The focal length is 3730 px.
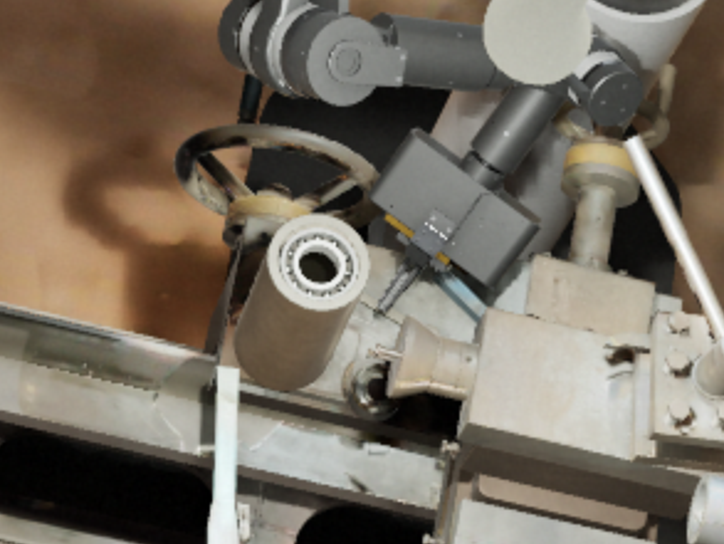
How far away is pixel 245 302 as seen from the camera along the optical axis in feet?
11.085

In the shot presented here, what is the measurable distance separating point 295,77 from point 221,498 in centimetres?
45.8

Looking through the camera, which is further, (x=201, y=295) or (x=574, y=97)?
(x=201, y=295)

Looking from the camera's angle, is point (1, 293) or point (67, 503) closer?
point (67, 503)

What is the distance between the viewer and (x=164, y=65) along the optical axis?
14.227 ft

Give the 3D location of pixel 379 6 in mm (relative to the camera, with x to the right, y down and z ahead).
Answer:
(20, -314, 4420)

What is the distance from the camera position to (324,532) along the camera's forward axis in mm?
3650

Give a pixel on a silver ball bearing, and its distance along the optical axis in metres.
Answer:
(334, 243), 3.297 metres

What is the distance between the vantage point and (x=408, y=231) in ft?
11.194

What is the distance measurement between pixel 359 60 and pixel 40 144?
1.263m

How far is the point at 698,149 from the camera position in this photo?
14.534 ft

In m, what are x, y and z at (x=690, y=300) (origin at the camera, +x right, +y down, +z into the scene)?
(0.384, 0.033, 4.353)

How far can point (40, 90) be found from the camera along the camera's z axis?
429.4cm

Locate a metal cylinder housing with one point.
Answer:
(273, 342)

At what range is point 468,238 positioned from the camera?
3.398 meters

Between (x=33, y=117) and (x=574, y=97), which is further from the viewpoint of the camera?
(x=33, y=117)

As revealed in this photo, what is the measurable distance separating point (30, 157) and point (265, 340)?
980 mm

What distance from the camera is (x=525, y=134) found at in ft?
11.079

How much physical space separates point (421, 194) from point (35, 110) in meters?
0.988
